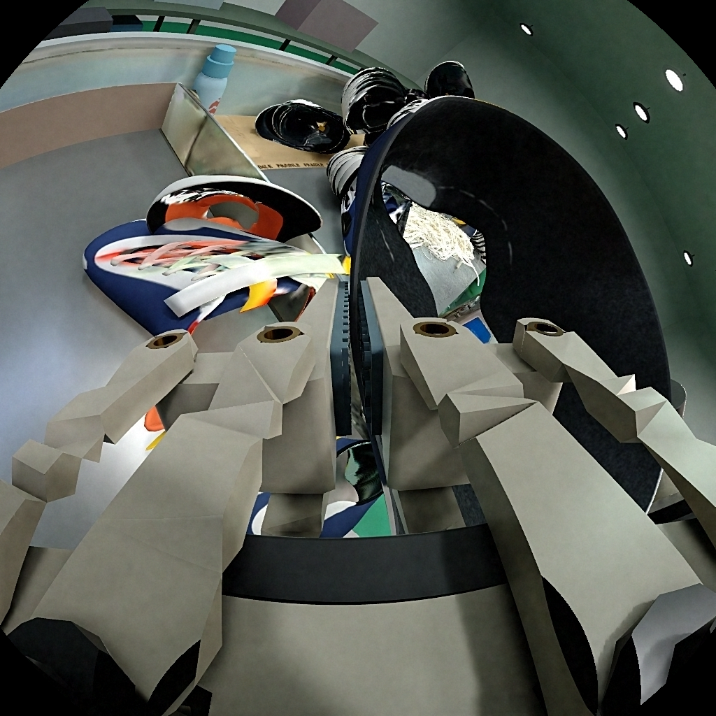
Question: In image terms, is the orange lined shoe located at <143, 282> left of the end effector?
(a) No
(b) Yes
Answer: (b) Yes

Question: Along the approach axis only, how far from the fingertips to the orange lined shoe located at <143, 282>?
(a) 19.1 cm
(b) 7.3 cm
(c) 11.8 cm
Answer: (a) 19.1 cm

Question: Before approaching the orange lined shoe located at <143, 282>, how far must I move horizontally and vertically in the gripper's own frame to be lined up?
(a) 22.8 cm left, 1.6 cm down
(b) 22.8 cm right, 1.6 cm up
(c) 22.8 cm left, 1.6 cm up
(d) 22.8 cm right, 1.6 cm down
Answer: (a) 22.8 cm left, 1.6 cm down

